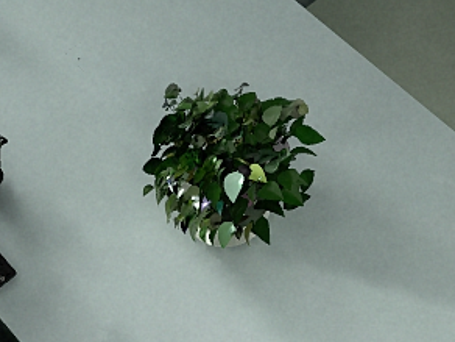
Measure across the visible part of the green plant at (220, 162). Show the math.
Real size ~ 38.3 cm
Edges: (152, 142), (308, 188)
Size in pixels = sqrt((308 - 152)**2 + (188 - 142)**2) = 163 px
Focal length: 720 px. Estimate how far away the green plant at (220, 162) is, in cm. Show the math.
Depth = focal length * real size / size in pixels = 720 * 38.3 / 163 = 169.2 cm
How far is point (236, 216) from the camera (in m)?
1.674
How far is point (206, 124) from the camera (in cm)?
173.0
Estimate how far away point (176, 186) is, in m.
1.632
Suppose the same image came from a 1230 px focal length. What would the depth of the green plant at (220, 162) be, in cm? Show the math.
Depth = focal length * real size / size in pixels = 1230 * 38.3 / 163 = 289.0 cm
